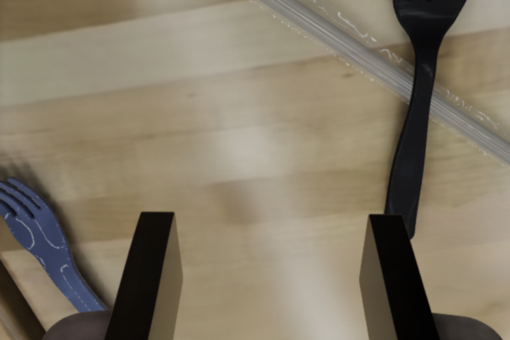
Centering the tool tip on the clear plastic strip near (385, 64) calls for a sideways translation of 44mm to the right.
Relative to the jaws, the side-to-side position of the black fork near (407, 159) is 59mm to the right.
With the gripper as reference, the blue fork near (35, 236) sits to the left.
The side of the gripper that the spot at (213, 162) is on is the left.
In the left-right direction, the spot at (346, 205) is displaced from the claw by 36mm to the right.
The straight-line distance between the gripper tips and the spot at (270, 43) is 110mm.
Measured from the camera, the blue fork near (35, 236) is 265mm away.
